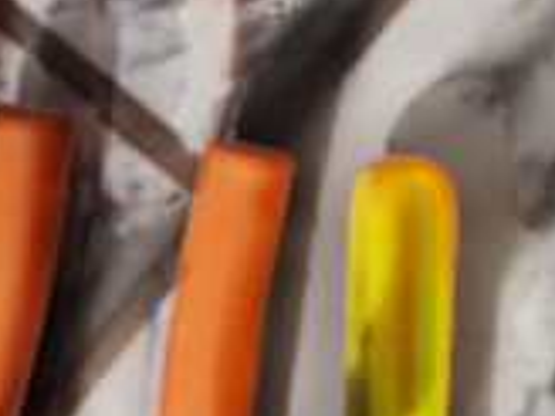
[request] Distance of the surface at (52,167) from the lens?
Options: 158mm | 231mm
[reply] 231mm
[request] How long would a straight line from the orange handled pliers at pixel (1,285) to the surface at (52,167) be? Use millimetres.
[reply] 20mm
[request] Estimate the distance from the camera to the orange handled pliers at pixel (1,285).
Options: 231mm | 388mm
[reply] 231mm
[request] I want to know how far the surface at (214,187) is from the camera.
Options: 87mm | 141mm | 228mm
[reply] 228mm
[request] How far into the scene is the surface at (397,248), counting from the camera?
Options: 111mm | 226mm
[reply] 226mm
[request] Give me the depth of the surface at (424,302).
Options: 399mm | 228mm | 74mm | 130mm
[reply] 228mm
